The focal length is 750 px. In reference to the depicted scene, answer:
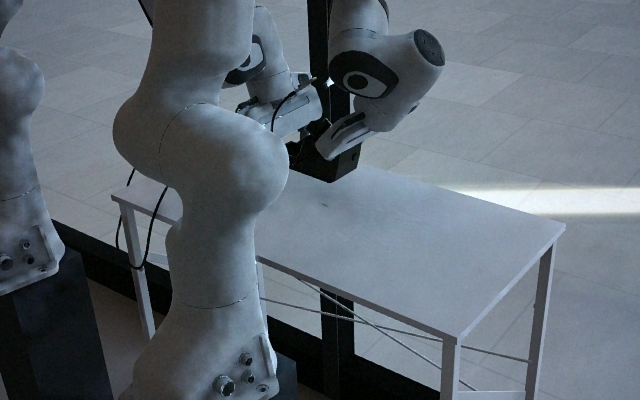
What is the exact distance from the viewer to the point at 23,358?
132.7 cm

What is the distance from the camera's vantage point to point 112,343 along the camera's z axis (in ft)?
7.555

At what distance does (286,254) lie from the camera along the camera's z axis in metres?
1.301

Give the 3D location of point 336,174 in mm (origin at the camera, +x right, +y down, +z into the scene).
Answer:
(30, -47, 1374)

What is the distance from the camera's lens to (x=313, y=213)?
1.426m

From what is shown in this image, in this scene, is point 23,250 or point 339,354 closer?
point 23,250

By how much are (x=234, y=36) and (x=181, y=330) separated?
37.9 centimetres

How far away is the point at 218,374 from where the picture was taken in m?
0.941

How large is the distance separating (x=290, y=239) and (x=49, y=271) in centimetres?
41.5

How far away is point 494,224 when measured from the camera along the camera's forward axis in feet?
4.473

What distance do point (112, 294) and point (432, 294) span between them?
1625 mm

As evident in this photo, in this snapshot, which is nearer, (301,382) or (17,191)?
(17,191)

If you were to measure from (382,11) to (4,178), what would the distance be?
664 millimetres

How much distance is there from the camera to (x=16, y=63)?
1091mm

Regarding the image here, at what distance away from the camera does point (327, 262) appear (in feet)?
4.178

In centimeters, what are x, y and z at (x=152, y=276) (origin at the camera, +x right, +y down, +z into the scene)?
(-53.8, 24.6, 240.4)

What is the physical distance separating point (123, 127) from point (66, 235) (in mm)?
1898

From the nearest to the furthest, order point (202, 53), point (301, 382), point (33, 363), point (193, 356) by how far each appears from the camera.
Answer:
point (202, 53)
point (193, 356)
point (33, 363)
point (301, 382)

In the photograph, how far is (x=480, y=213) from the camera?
1.401 metres

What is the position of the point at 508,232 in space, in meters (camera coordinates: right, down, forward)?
(0.337, 0.058, 1.337)

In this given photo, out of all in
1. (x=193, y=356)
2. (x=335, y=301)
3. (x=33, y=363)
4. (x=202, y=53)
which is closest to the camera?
(x=202, y=53)

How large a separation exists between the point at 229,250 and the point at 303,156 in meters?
0.548
